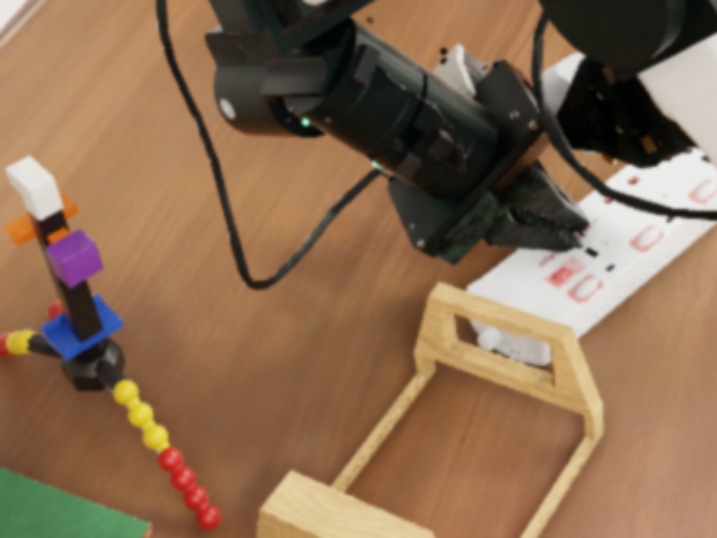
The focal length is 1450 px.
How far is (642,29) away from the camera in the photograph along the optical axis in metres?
0.500

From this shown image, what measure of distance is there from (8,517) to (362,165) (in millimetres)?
376

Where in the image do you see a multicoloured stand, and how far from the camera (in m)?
[70,266], 0.694 m

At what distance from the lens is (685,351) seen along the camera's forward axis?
80.8cm

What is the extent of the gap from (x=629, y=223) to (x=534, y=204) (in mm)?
89

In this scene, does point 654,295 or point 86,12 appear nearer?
point 654,295

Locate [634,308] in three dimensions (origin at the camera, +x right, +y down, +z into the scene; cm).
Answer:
(16.0, 2.3, 83.7)

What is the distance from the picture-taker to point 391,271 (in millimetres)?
886

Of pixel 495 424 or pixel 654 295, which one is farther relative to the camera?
pixel 654 295

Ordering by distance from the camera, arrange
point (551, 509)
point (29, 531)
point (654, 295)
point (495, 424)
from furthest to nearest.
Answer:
point (654, 295) → point (495, 424) → point (551, 509) → point (29, 531)

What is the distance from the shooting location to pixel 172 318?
0.880m

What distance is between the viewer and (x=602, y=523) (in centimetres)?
73.0

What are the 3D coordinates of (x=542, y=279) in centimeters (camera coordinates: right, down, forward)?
(10.5, 0.6, 82.9)

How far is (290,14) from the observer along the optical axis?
695 mm

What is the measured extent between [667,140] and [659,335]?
137mm

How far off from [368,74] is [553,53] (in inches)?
13.66

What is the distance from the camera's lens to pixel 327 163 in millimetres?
972

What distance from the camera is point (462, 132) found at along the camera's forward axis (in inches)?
30.02
